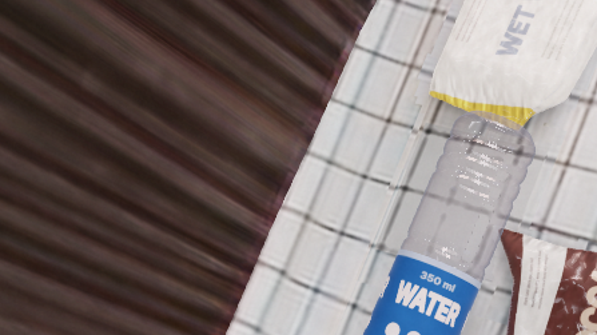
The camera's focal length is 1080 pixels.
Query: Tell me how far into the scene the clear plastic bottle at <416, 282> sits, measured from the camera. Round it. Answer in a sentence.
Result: Seen from the camera, the clear plastic bottle at <416, 282> lies at a depth of 70 cm.
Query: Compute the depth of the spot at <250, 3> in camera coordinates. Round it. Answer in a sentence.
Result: The distance between the camera and the spot at <250, 3> comes out to 86 cm.
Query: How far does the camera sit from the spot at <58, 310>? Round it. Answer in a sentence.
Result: The camera is separated from the spot at <58, 310> by 76 cm.
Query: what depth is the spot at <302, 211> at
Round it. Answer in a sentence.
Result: The distance between the camera and the spot at <302, 211> comes out to 82 cm.
